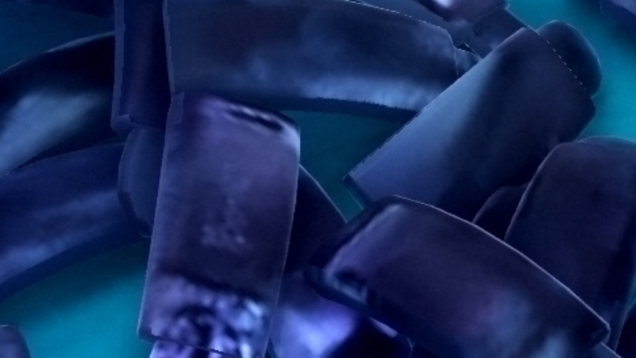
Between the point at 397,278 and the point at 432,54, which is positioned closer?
the point at 397,278

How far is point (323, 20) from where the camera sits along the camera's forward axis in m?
0.699

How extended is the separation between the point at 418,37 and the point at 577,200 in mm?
56

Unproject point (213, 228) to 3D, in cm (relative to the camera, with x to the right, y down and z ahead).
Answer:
(-1.9, 0.9, 66.2)

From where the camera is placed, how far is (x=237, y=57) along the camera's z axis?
0.690 m

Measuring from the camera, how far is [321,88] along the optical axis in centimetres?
69.0

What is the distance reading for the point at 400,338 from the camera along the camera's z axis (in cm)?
66.5

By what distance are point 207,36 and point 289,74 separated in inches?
0.68

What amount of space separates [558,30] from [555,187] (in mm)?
59

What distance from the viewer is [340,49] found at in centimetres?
69.6

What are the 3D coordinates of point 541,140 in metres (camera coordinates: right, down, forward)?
(0.043, -0.007, 0.699)

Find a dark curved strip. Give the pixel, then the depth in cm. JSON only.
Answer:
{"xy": [244, 45], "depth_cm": 69.2}

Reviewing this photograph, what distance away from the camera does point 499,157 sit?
69.2cm

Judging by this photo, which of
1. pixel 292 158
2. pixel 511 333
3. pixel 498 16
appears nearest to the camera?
pixel 511 333

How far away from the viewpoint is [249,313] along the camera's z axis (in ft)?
2.152

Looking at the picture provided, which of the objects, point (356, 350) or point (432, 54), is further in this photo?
point (432, 54)

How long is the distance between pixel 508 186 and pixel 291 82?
4.6 centimetres

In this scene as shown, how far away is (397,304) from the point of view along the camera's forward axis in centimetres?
64.8
